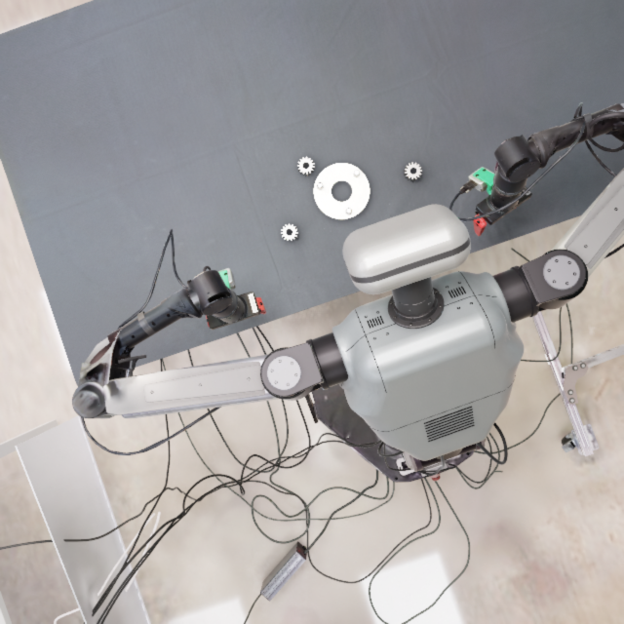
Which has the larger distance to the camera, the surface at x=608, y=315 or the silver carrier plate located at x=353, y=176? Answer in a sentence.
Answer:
The surface at x=608, y=315 is further.
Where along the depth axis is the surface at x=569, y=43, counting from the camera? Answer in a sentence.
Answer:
Its depth is about 1.56 m.
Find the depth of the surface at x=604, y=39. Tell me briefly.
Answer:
Depth: 1.56 m.
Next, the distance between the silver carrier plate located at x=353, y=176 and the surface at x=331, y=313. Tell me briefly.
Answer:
roughly 0.97 m
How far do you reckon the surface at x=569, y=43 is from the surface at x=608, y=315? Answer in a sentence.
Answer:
They're about 1.23 m apart.
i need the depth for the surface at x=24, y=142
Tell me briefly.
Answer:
Estimated at 1.60 m.
